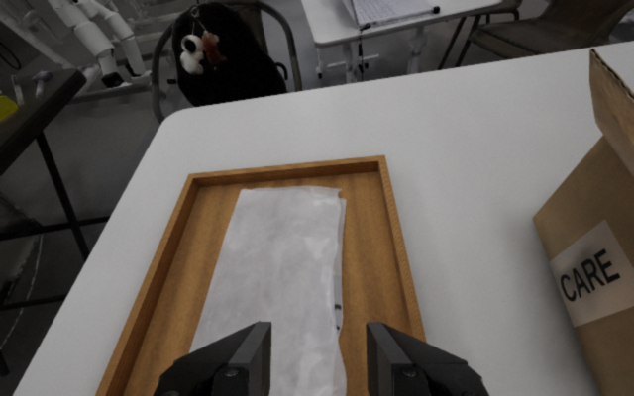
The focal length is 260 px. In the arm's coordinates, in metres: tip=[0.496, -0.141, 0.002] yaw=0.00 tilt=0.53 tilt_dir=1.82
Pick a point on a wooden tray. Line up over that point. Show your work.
Wooden tray: pixel (106, 387)
Spot straight below the gripper: (336, 372)
Offset right in the picture ≈ -0.161 m
Offset up in the picture ≈ -0.009 m
Picture right, in the arm's axes = (cos(yaw), sin(yaw)) = (cos(0.00), sin(0.00)) = (1.000, 0.000)
Picture up, in the arm's axes = (-sin(yaw), cos(yaw)) = (0.000, 1.000)
Move = offset right × picture right + offset up × picture up = -0.161 × (1.000, 0.000) + (-0.009) × (0.000, 1.000) = (-0.161, -0.009) m
Target = tip + move = (0.496, -0.141) + (-0.161, -0.009) = (0.335, -0.150) m
Length of the move = √((-0.161)² + (-0.009)²) = 0.161 m
Lined up to begin with (within 0.02 m)? 0.161 ≥ 0.02, so no
